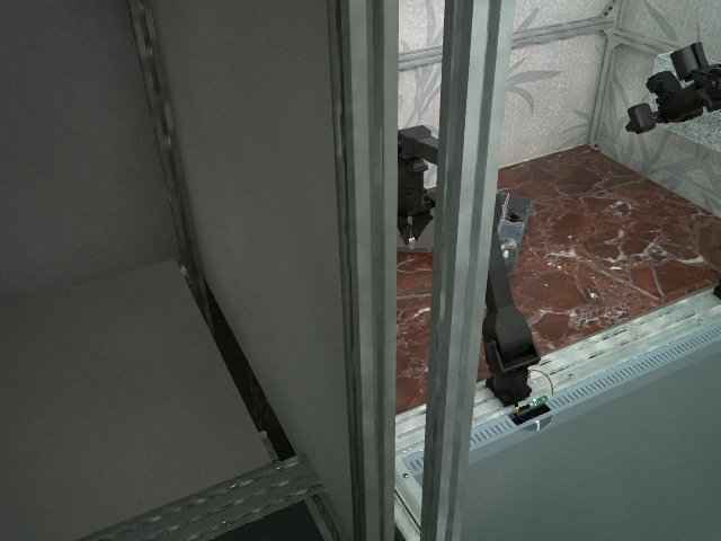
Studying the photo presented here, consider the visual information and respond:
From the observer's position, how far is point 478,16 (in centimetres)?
51.6

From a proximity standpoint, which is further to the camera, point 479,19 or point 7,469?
point 7,469

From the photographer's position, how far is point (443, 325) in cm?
72.6

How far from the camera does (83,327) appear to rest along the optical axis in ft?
4.955

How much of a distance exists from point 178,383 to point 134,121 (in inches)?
23.50

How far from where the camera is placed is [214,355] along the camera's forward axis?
1427 millimetres

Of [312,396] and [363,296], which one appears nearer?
[363,296]

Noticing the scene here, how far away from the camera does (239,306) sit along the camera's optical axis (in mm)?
1421

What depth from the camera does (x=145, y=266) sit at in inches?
66.58

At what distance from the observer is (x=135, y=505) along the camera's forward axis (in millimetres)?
1140

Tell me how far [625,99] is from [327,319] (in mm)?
1556

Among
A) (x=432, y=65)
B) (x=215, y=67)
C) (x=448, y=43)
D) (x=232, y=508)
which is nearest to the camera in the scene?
(x=448, y=43)

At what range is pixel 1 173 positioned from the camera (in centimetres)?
146.7

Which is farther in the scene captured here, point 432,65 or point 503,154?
point 503,154

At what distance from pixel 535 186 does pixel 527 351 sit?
80.1cm

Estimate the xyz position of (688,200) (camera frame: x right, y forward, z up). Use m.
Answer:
(0.927, 1.955, 0.199)

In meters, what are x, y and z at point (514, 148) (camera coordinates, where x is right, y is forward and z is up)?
(0.466, 2.099, 0.371)

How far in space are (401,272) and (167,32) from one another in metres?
0.732

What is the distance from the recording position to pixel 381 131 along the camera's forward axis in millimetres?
538

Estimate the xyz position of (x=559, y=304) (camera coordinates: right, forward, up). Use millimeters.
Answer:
(441, 1534, -76)

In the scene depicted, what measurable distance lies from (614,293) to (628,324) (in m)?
0.107

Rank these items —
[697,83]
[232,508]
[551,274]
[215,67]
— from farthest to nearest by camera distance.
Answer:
1. [551,274]
2. [697,83]
3. [232,508]
4. [215,67]

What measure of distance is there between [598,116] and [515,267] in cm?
78.2
